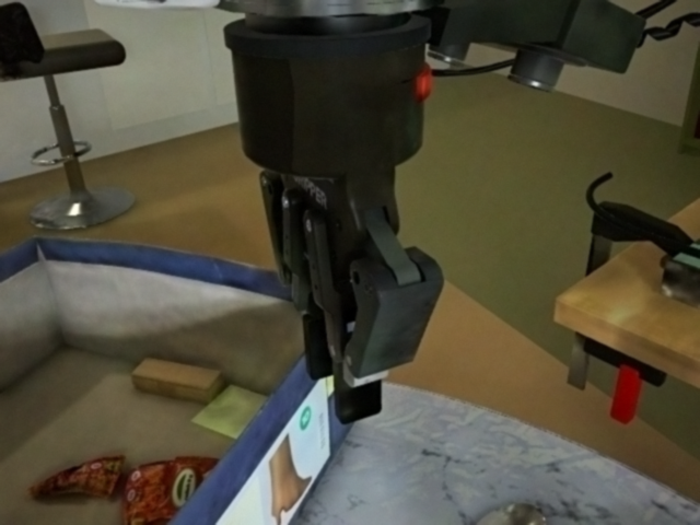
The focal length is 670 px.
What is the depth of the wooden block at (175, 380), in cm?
57.5
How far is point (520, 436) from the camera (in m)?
0.516
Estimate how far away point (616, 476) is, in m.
0.478
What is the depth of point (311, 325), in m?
0.328
